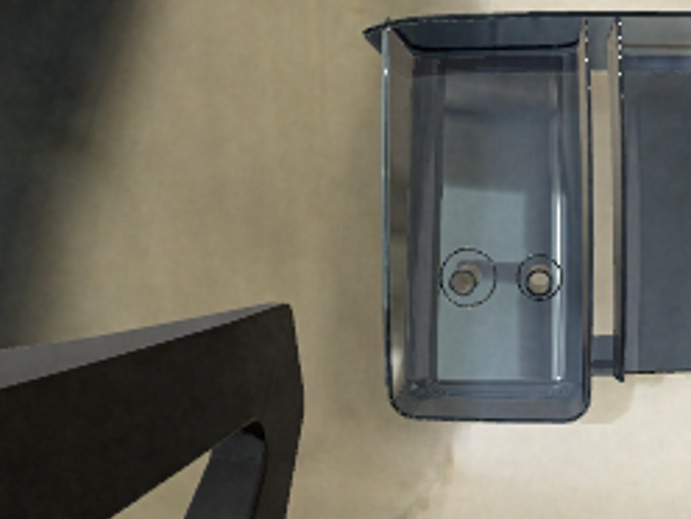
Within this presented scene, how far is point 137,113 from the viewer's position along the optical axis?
0.196 m

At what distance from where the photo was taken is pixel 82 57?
6.81 inches

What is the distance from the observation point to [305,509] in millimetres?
228

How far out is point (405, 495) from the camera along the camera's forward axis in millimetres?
231

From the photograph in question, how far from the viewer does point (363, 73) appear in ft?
0.991

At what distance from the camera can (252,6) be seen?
24.4cm

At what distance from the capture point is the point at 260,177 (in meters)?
0.253

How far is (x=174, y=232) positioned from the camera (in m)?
0.213

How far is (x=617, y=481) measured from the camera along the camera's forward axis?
0.220 metres

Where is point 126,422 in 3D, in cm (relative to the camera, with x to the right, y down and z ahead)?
(-1.4, 1.0, 3.9)

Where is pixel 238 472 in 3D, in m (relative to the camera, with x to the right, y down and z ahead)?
(-0.011, 0.021, 0.062)

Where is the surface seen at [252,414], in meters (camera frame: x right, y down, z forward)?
(-0.009, 0.014, 0.059)
